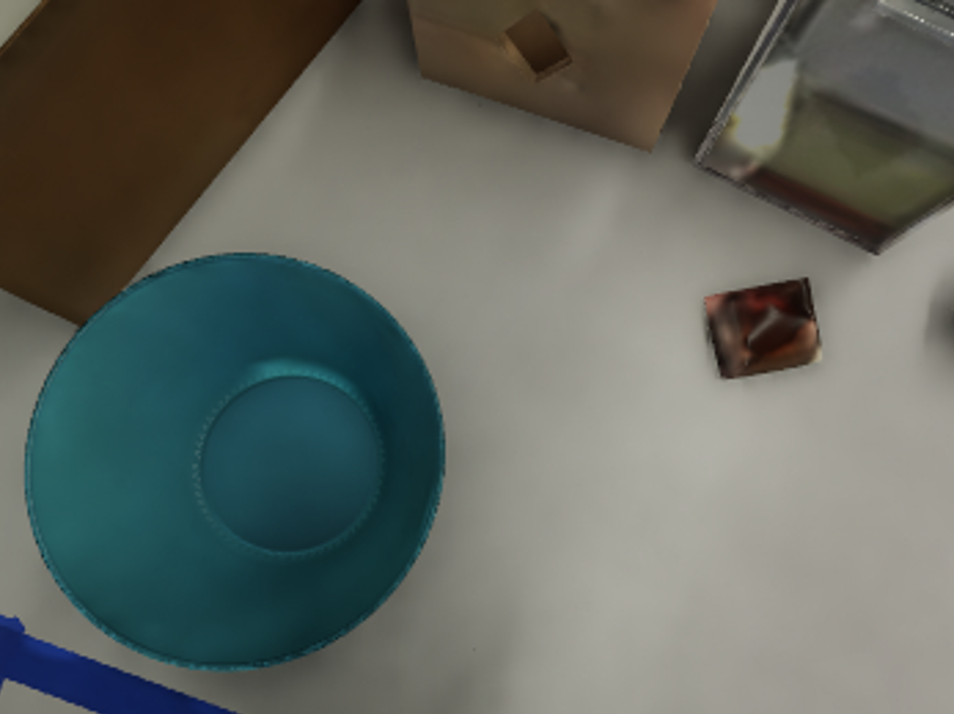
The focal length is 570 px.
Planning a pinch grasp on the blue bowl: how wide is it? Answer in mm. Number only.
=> 179
